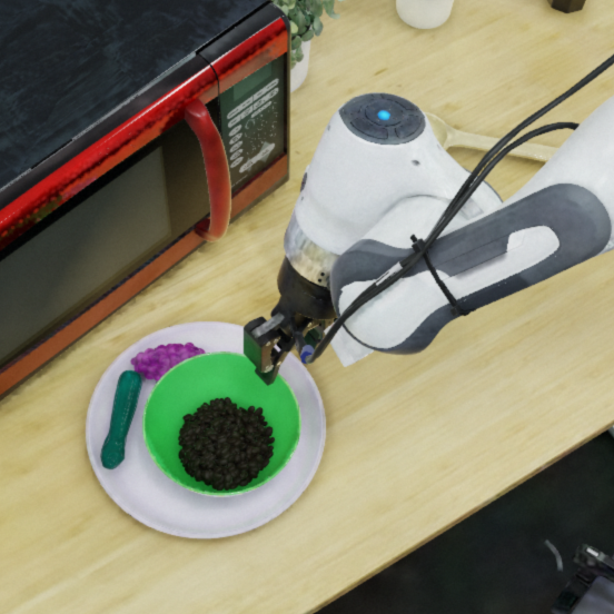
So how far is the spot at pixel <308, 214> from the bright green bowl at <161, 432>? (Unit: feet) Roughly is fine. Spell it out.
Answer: One foot
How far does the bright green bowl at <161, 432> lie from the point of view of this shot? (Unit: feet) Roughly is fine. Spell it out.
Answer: Five feet
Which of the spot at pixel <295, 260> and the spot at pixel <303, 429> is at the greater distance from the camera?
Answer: The spot at pixel <303, 429>
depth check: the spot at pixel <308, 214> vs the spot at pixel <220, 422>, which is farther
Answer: The spot at pixel <220, 422>
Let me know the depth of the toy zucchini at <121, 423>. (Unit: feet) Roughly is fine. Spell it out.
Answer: Five feet
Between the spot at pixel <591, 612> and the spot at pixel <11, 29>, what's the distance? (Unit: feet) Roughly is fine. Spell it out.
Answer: Three feet
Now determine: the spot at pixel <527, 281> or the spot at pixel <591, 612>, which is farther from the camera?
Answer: The spot at pixel <591, 612>
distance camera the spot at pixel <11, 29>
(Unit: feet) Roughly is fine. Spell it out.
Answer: Five feet
